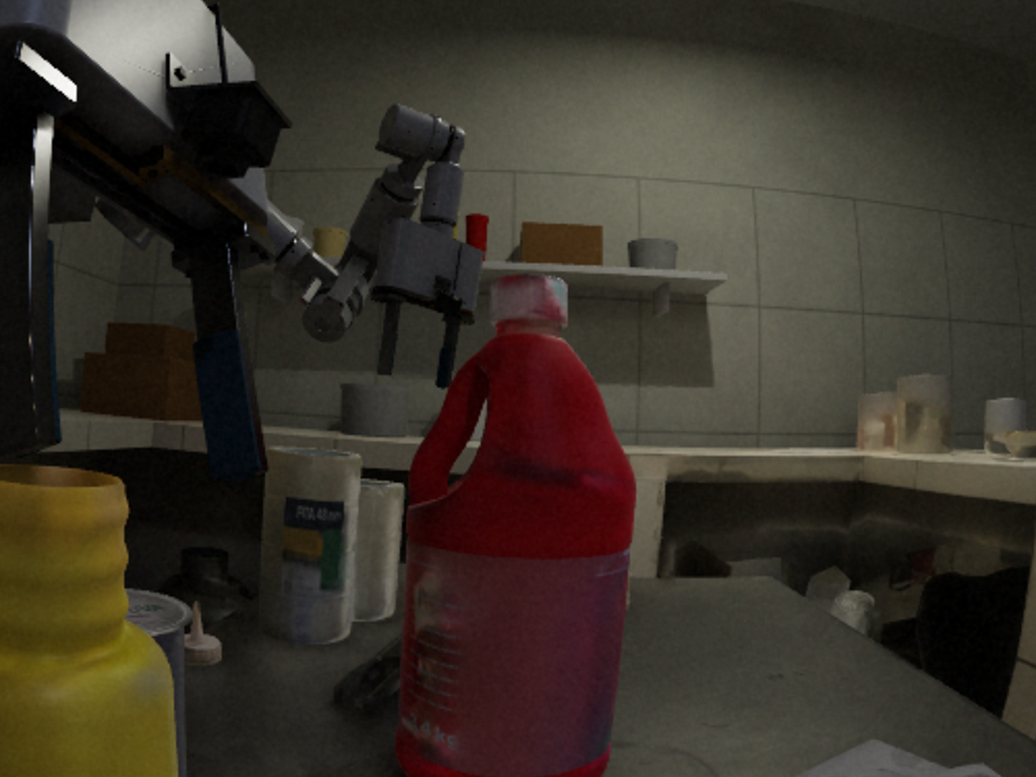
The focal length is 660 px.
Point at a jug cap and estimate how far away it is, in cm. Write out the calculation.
Location: (519, 297)
Endpoints: (491, 299), (567, 302)
Apparent size = sqrt((567 - 491)^2 + (302 - 299)^2) = 76 px
Actual size ≈ 4.5 cm
Distance from the camera = focal length * actual size / apparent size = 660 * 4.5 / 76 = 39.1 cm
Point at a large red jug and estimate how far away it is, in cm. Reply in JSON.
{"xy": [558, 597], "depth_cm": 30.7}
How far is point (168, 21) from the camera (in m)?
0.211
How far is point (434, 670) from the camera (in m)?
0.319
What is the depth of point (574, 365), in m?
0.361
